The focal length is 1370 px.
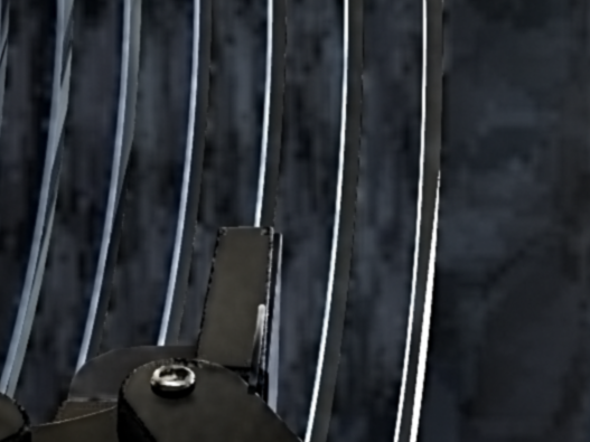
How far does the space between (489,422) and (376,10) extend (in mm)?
143

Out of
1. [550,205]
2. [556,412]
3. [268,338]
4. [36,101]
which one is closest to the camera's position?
[268,338]

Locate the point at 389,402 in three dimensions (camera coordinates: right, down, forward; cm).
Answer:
(2.8, 5.4, 40.8)

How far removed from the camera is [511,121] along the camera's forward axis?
0.442 m

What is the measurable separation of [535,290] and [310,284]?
69 mm

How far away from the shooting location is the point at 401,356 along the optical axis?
416 mm

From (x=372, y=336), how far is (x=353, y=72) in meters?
0.280

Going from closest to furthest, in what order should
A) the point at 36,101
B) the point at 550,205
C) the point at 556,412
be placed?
the point at 556,412 < the point at 550,205 < the point at 36,101

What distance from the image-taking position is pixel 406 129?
446 millimetres

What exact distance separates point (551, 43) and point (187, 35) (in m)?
0.121

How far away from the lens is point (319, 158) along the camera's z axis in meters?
0.447

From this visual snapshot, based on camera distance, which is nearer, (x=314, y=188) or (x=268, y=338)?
(x=268, y=338)

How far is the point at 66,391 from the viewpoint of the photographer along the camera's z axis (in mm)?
425

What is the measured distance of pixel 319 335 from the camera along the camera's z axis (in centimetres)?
42.2

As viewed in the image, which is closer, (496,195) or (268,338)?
(268,338)

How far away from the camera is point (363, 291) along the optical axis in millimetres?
428

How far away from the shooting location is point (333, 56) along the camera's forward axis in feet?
1.492

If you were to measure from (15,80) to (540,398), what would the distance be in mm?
211

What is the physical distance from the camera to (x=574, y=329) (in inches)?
16.34

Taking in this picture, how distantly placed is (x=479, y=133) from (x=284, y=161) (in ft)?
0.208

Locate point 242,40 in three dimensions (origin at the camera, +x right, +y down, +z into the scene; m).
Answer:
(-0.018, -0.061, 0.461)

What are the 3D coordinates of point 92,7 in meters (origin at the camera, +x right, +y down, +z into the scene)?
(-0.070, -0.074, 0.474)

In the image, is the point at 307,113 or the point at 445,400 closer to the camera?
the point at 445,400
